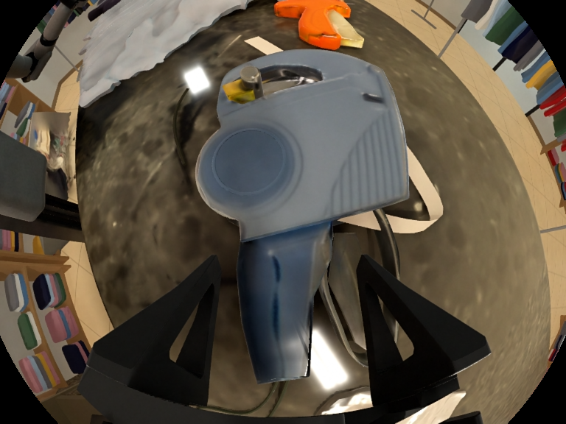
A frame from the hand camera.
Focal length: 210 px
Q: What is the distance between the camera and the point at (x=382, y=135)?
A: 11.9cm.
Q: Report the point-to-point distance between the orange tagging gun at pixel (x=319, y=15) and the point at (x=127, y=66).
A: That's roughly 26.6cm.
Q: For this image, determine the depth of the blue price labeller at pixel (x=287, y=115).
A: That's 12.2cm.
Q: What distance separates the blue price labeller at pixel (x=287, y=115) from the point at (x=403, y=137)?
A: Around 7.7cm, point to point.
